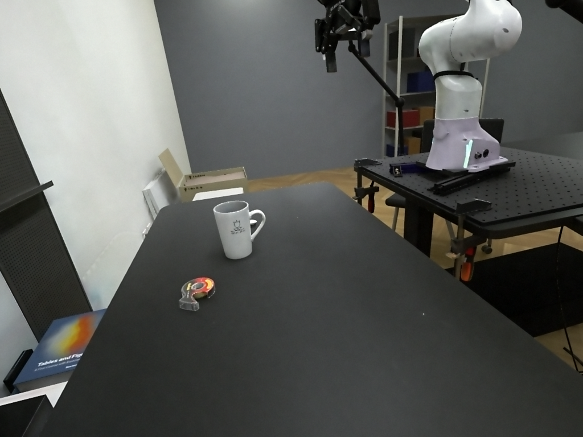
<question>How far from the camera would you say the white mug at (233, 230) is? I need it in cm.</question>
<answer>Approximately 73.2 centimeters</answer>
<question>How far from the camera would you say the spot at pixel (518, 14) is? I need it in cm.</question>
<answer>Approximately 69.4 centimeters</answer>
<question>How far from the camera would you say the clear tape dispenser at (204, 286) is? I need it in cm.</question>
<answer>Approximately 64.2 centimeters</answer>
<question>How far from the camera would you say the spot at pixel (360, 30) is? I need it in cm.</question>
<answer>Approximately 52.4 centimeters</answer>
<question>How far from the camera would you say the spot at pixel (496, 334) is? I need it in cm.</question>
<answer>Approximately 47.6 centimeters</answer>
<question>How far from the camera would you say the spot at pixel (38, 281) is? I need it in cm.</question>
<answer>Approximately 102.9 centimeters</answer>
